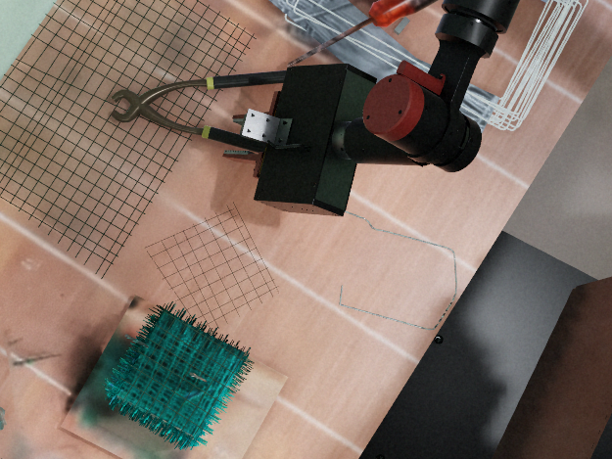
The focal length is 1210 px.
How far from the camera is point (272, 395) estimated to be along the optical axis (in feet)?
4.096

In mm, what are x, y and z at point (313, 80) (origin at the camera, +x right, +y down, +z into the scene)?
(8, -144, 1168)

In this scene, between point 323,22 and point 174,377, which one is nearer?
point 174,377

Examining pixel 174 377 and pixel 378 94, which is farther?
pixel 174 377

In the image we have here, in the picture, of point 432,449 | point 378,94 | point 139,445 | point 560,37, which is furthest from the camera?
point 432,449

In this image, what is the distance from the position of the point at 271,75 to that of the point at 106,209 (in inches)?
8.94

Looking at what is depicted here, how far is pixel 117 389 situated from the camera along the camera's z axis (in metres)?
1.115

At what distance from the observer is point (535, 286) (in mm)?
1731

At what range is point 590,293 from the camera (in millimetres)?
1125

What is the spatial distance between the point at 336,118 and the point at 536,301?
2.287 ft

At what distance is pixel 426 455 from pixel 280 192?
2.191 feet

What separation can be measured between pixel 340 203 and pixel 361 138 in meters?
0.077

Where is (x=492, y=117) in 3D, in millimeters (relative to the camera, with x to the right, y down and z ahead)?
(203, -122, 1314)

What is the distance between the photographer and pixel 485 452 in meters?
1.697

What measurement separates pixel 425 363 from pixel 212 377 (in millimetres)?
649

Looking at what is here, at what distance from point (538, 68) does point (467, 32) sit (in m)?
0.347

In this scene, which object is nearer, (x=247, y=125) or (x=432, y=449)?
(x=247, y=125)

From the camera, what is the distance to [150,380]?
1110mm

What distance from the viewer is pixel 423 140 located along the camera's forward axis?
993mm

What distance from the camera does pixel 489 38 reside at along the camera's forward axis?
39.55 inches

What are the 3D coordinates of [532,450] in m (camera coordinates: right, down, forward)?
(0.197, 0.193, 1.050)

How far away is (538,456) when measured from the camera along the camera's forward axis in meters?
1.022

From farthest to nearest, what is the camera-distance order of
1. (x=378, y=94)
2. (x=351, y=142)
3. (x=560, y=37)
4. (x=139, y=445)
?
(x=560, y=37) → (x=139, y=445) → (x=351, y=142) → (x=378, y=94)
